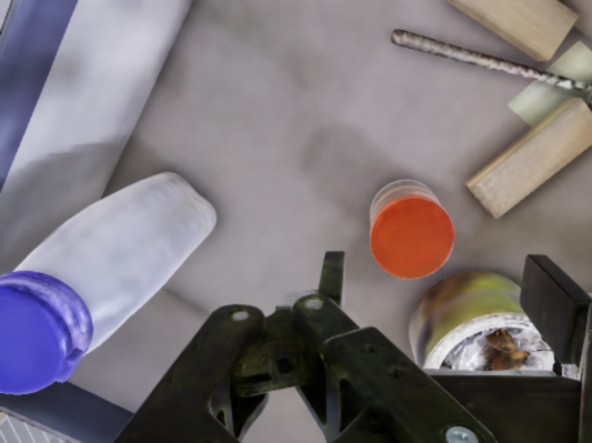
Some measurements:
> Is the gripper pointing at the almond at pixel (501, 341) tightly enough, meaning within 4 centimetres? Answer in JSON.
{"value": false}
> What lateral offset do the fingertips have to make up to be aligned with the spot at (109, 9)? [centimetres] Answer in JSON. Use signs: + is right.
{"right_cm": -12.4}
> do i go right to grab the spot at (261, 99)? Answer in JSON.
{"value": false}
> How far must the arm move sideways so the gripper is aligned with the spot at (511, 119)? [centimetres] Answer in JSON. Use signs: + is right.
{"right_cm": 6.2}
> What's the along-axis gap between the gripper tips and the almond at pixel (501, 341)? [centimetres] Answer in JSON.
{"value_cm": 6.0}
